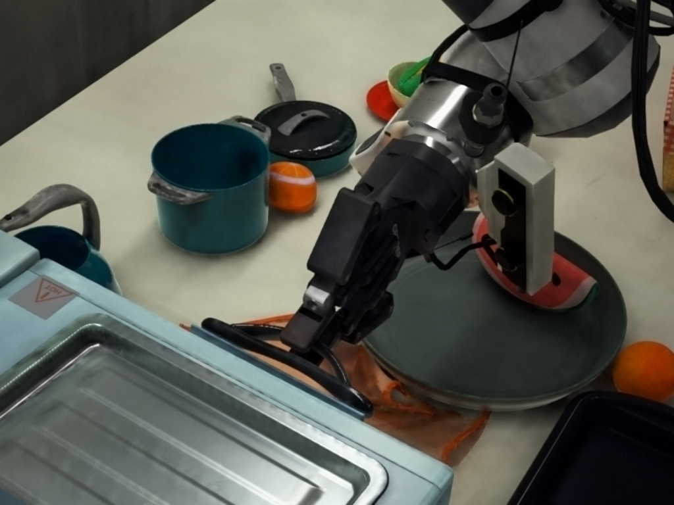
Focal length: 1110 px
The range from the camera to the lidded frying pan at (293, 130) is 118 cm.
The orange at (291, 186) is at a depth of 111 cm.
In the real scene, the orange at (291, 186) and the point at (552, 24) are separated by 43 cm, point to point.
Of the two, the point at (257, 365) and the teal pot at (199, 185), the farther is the teal pot at (199, 185).
The distance between the lens and the point at (388, 136) is 82 cm.
The z-distance from the camera to the point at (552, 24) is 73 cm.
Of the point at (214, 417) and the point at (218, 207), the more remote from the camera is the point at (218, 207).
